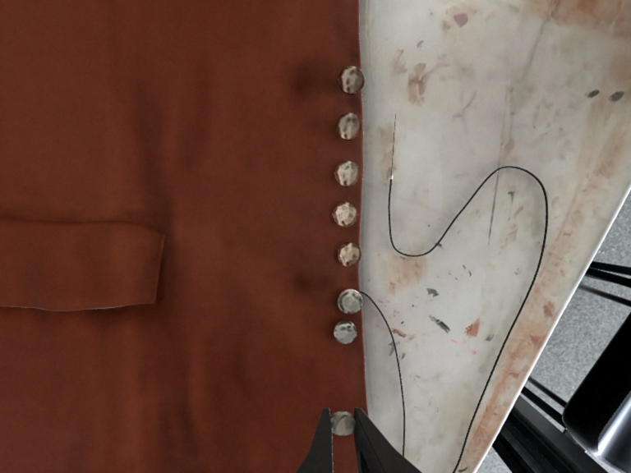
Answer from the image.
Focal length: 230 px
Tell which is farther away: the shiny round disc at pixel (346, 424) or pixel (158, 321).
Pixel (158, 321).
Tell me the distance from the viewpoint to pixel (181, 38). (Unit: centimetres) A rough figure will do.
12 cm.
How far from the camera would you say pixel (243, 361) is? (Unit: centimetres) A rough figure will do.
13 cm.
